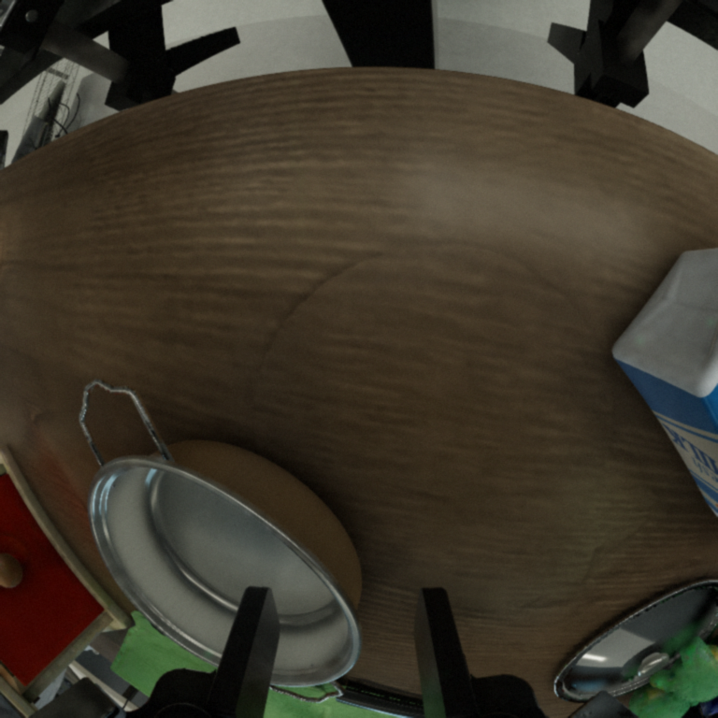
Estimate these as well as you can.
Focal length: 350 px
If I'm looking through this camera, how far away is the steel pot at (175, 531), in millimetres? 119 millimetres.
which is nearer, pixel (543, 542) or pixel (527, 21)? Pixel (543, 542).
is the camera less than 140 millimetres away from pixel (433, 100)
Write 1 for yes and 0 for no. 1
